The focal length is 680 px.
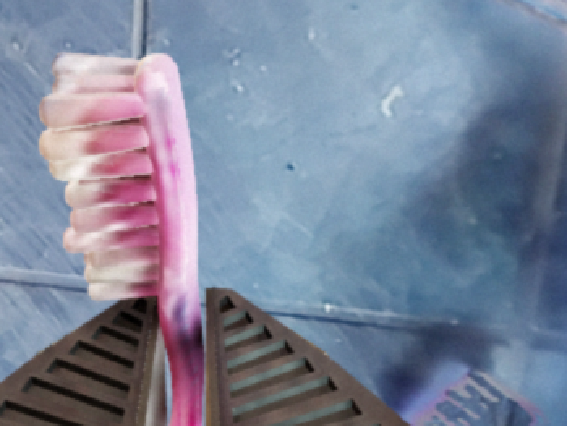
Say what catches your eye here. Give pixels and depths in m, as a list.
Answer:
- pink toothbrush [130, 232]: 0.088 m

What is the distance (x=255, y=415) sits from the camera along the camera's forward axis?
0.272 ft

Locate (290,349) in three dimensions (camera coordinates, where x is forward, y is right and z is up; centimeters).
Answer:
(9.4, 0.1, -1.9)

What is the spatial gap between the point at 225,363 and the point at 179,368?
18 millimetres

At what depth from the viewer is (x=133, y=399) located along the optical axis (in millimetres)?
82

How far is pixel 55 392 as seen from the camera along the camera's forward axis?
0.084 m

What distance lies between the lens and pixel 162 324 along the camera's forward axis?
9.8cm

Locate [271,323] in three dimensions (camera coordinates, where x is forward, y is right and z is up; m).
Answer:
(0.100, -0.002, -0.016)

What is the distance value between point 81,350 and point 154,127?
1.39 inches

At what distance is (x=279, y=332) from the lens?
0.097 m

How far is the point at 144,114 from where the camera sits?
77 millimetres

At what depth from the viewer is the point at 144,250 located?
3.56 inches

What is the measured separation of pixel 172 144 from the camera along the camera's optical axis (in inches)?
3.11

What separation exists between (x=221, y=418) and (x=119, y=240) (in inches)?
1.03
